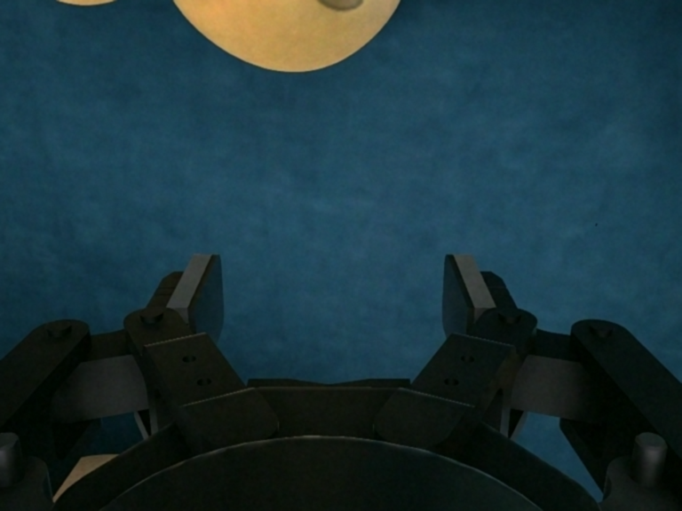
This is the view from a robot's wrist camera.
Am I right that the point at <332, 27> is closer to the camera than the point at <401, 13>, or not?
yes
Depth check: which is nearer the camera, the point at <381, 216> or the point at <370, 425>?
the point at <370, 425>
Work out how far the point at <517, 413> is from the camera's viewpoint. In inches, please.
6.5 in
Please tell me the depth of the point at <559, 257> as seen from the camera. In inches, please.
16.1 in
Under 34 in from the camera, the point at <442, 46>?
yes
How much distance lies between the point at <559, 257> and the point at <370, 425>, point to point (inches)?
11.9 in
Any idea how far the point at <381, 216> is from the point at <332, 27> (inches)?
5.9 in
